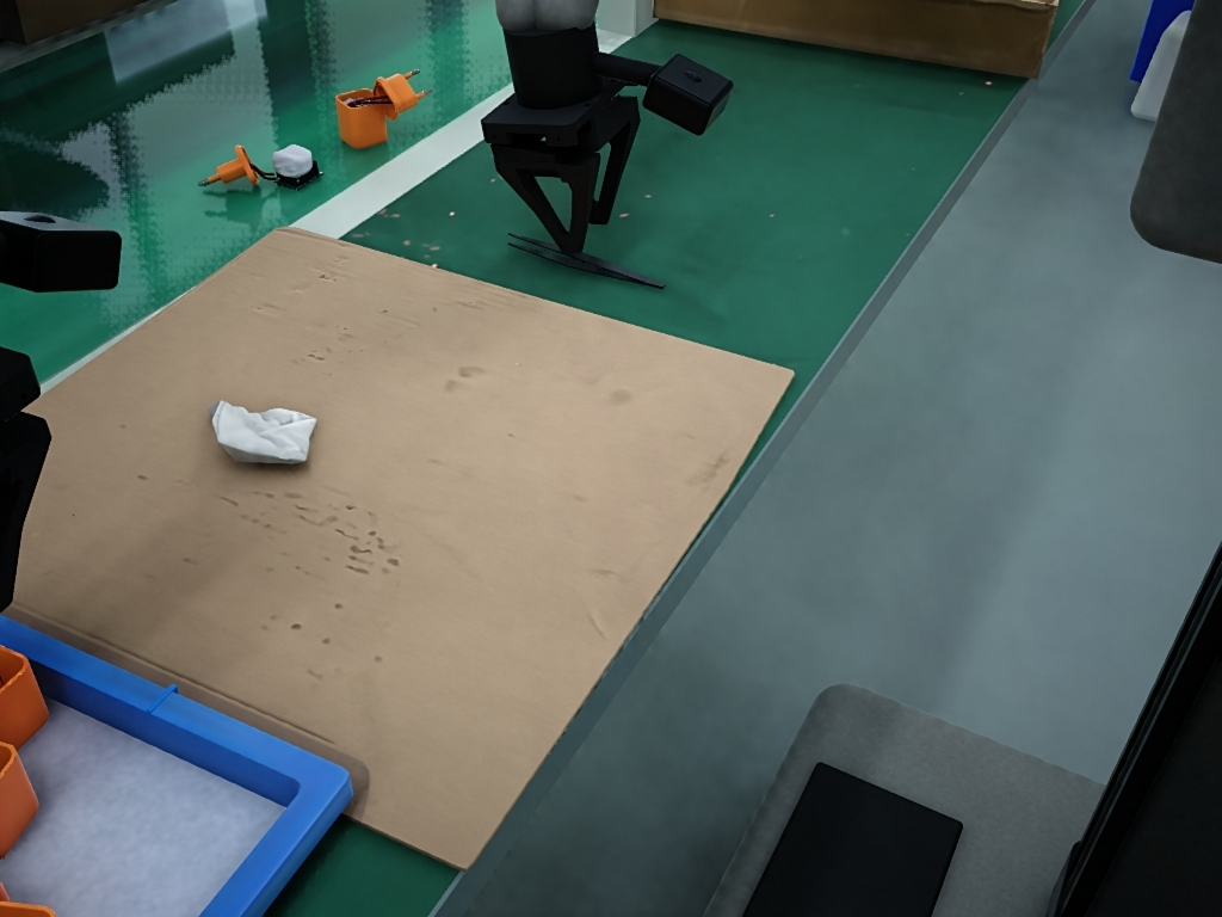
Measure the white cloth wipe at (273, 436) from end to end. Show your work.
Real size ≈ 4.9 cm
Endpoints: (215, 429), (308, 441)
Size in pixels = √((308 − 215)² + (441 − 429)²) = 94 px
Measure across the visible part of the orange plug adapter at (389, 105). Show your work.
Real size ≈ 8.1 cm
Endpoints: (339, 128), (430, 88)
Size in pixels = √((430 − 339)² + (128 − 88)²) = 99 px
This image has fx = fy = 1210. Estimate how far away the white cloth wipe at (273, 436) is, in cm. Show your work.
Depth = focal length × real size ÷ size in pixels = 1210 × 4.9 ÷ 94 = 63.1 cm
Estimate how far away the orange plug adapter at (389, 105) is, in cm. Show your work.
Depth = focal length × real size ÷ size in pixels = 1210 × 8.1 ÷ 99 = 99.0 cm
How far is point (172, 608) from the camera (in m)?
0.574
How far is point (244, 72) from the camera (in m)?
1.093
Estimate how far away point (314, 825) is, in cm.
46.5
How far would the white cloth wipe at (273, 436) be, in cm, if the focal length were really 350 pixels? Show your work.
Depth = focal length × real size ÷ size in pixels = 350 × 4.9 ÷ 94 = 18.2 cm
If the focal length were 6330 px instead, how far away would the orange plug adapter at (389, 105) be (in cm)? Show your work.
Depth = focal length × real size ÷ size in pixels = 6330 × 8.1 ÷ 99 = 517.9 cm
